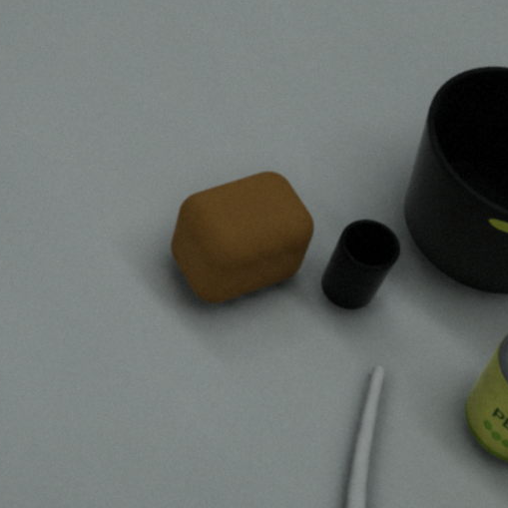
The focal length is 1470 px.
From where this photo was taken, how far away is the white curved rod? Measure in mm. Tell me briefly. -> The white curved rod appears at a camera distance of 646 mm.
Before I go further, how long is the black beaker? Measure in mm. Tell me briefly. -> Judging from the image, the black beaker is about 47 mm long.
Judging by the image, how wide do you think the toy loaf is? Measure in mm. Tell me briefly. -> From the image, the width of the toy loaf is estimated at 69 mm.
distance camera the toy loaf
Measure in mm. Tell me briefly. -> The camera is separated from the toy loaf by 677 mm.
open gripper how much for the black beaker? Measure in mm. Tell me briefly. -> Side to side, the width of the black beaker is about 28 mm.
